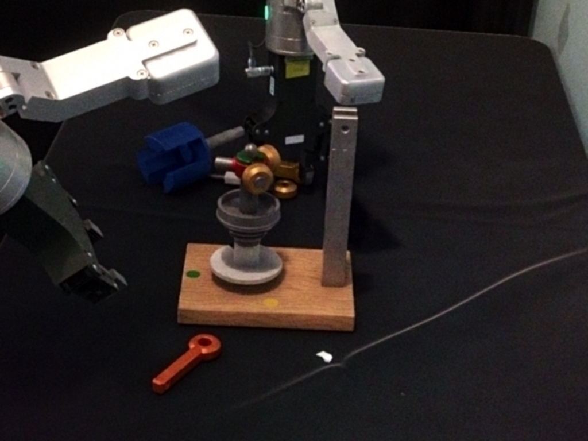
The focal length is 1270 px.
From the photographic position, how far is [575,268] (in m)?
1.21

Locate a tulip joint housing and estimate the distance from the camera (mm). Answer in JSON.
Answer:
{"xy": [183, 162], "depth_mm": 1335}

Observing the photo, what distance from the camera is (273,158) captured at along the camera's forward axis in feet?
3.55

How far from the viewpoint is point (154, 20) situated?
27.60 inches

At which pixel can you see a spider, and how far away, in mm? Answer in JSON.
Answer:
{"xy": [238, 167], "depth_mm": 1071}

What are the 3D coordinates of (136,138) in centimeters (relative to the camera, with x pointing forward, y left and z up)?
(141.4, 17.6, 9.1)

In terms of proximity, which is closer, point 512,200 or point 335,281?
point 335,281

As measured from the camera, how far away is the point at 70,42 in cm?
202.4

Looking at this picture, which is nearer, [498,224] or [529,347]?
[529,347]

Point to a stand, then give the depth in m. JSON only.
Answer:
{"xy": [294, 293], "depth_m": 1.113}

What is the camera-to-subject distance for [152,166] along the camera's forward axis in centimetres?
131.3

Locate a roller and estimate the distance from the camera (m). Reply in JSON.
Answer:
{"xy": [288, 190], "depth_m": 1.298}

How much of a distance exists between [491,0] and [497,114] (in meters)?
0.44

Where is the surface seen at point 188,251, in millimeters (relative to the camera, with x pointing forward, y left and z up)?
(1167, 98, -28)

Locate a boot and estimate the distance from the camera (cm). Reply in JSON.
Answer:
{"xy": [252, 225], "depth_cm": 107.8}

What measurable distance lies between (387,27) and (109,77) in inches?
44.73

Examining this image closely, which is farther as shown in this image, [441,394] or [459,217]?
[459,217]

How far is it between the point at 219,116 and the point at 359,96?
404mm

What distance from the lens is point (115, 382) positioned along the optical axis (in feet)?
3.33

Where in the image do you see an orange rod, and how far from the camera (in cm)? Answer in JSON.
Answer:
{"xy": [201, 349], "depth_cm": 104.2}

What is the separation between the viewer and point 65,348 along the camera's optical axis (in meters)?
1.05

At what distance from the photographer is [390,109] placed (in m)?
1.52

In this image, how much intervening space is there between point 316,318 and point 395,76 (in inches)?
23.65
